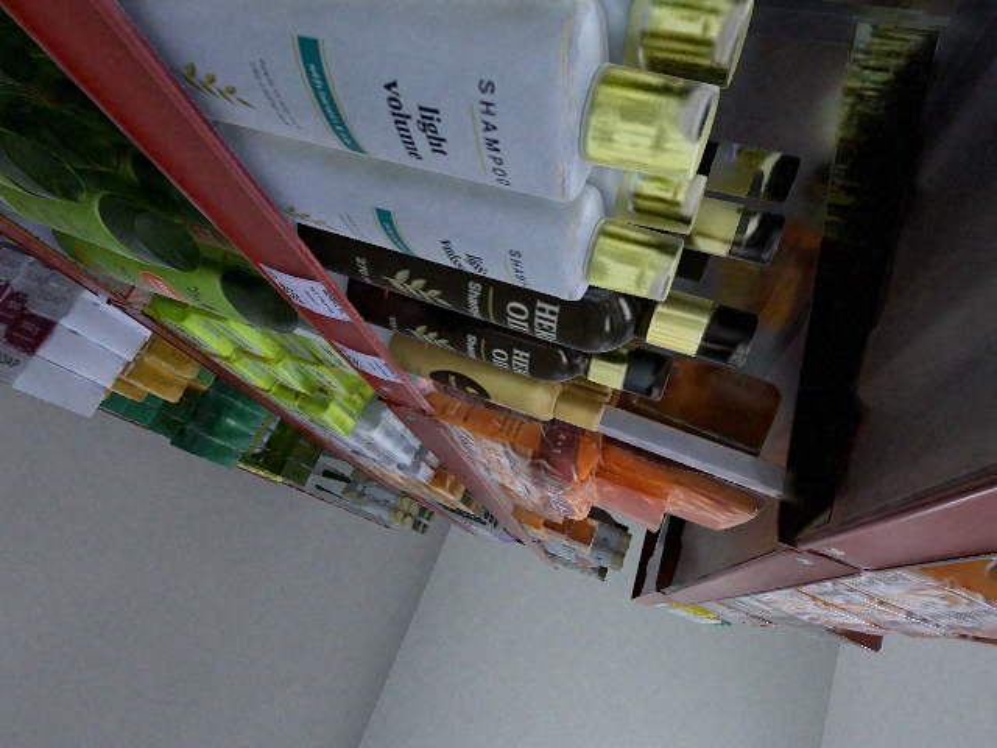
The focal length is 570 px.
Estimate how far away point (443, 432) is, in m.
0.484
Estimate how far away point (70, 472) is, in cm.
133.0
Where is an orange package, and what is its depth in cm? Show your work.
Location: (539, 454)
Endpoints: (455, 440), (733, 525)
Apparent span = √((733 - 455)² + (525 - 440)²) = 291 px
Real span ≈ 23.7 cm
Distance from the camera = focal length × real span / apparent span = 570 × 23.7 / 291 = 46.4 cm
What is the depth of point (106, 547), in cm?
148.6
